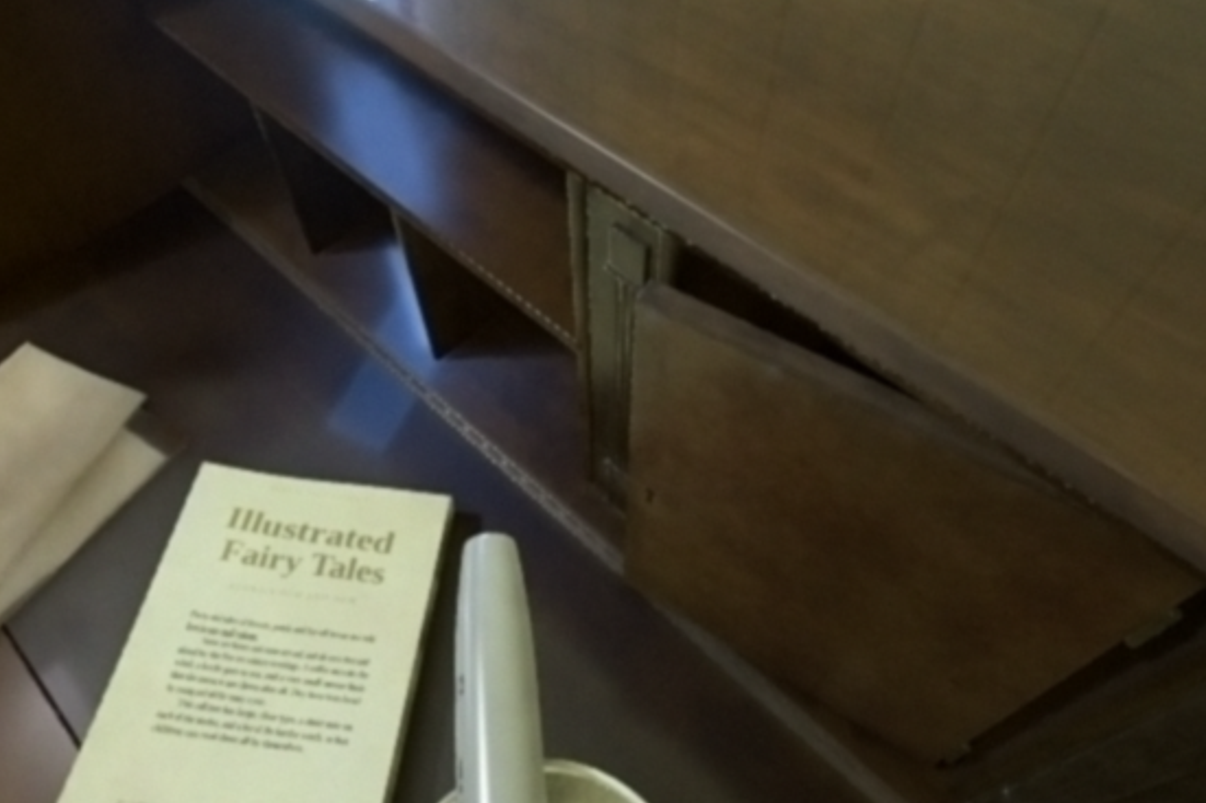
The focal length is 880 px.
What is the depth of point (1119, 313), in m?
0.208
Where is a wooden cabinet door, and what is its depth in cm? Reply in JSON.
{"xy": [740, 528], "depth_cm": 31.3}
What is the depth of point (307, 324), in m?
0.531
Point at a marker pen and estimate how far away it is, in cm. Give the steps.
Location: (484, 710)
Opposite edges: (455, 770), (542, 765)
Span in pixels = √((542 - 455)² + (770 - 765)²) = 87 px
Actual span ≈ 1.6 cm
Distance = focal length × actual span / span in pixels = 880 × 1.6 / 87 = 16.2 cm
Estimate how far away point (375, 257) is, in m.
0.558
